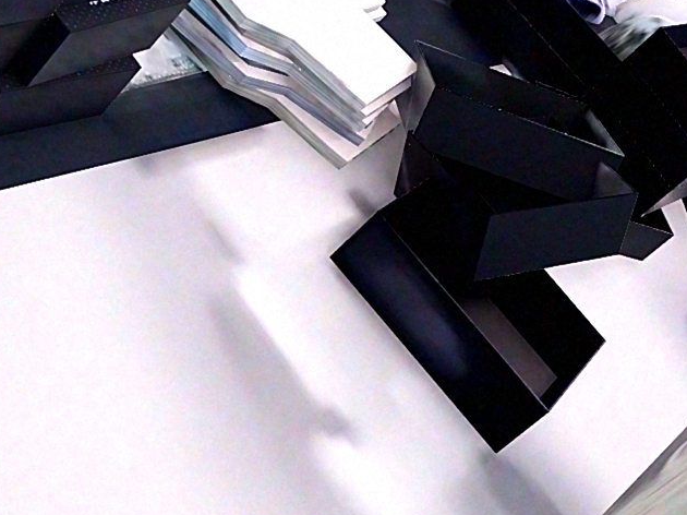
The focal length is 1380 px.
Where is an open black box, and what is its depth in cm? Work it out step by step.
Position in the image: (511, 342)
Edge pixels: (387, 204), (556, 403)
Apparent size = √((556 − 387)² + (403 − 204)²) = 261 px
Actual size ≈ 20.2 cm
Distance from the camera = focal length × actual size ÷ apparent size = 1380 × 20.2 ÷ 261 = 106.8 cm
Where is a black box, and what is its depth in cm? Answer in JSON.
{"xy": [457, 99], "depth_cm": 112.8}
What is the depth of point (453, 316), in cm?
101.9
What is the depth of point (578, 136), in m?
1.284
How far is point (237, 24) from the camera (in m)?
1.079
